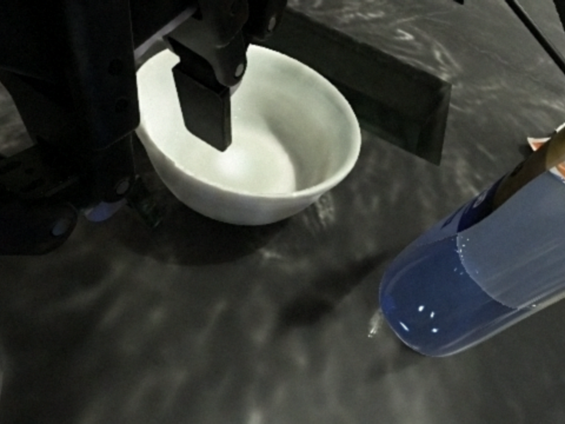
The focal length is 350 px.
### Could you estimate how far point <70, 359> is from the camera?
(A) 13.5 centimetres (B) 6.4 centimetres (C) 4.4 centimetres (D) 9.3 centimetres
A

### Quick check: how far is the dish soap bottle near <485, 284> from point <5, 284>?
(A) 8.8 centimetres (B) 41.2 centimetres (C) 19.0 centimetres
C

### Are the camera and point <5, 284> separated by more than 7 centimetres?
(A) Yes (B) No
A

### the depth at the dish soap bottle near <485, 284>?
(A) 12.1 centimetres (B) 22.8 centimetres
A

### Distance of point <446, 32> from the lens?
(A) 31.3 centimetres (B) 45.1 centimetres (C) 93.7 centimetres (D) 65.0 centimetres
B

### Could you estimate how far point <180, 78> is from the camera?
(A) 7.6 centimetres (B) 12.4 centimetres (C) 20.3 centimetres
B

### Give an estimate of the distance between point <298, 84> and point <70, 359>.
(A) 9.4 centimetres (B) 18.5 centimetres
B

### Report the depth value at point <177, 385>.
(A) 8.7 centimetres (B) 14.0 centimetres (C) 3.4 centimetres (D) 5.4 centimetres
B

